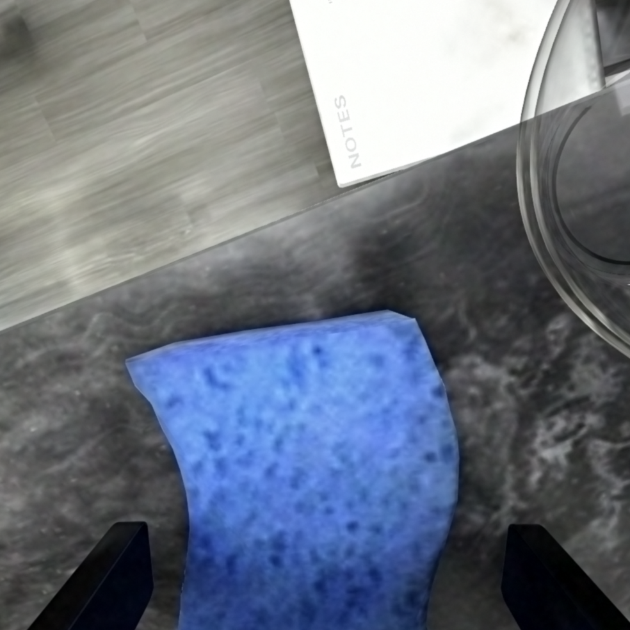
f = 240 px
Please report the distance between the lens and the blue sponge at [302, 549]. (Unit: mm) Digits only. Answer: 62
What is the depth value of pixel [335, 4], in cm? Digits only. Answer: 16.2
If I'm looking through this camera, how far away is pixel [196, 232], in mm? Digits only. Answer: 909
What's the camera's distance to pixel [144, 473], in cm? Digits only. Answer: 8.7
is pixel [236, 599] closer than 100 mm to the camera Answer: yes
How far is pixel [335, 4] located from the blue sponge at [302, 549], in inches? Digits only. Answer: 11.7
